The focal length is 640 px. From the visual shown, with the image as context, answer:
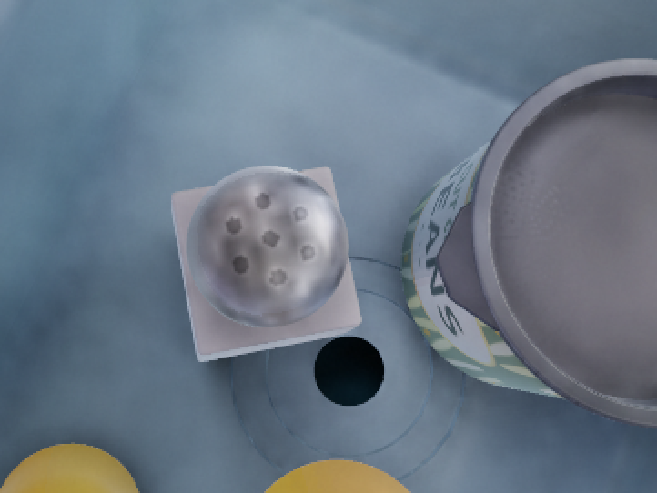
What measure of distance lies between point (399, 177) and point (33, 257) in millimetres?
95

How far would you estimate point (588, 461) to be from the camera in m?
0.17

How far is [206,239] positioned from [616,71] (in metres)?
0.08

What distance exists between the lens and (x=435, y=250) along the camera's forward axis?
14.0 centimetres

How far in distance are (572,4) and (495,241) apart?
0.218 feet

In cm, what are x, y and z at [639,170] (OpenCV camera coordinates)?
(5.8, -1.4, 12.7)

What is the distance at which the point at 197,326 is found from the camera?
0.11 m

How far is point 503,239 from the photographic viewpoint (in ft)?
0.40

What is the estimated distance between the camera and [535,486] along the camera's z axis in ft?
0.55

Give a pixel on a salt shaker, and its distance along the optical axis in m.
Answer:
(250, 241), 0.088 m

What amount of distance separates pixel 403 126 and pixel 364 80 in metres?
0.02

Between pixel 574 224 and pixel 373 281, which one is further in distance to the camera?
pixel 373 281

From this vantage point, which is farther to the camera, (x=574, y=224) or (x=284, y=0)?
(x=284, y=0)

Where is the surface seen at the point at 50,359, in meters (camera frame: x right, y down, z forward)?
(-0.069, 0.028, 0.154)

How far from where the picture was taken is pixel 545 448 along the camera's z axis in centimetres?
16.9

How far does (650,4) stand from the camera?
0.14 metres

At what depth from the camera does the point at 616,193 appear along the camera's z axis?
0.13 m

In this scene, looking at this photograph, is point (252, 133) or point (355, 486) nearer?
point (355, 486)
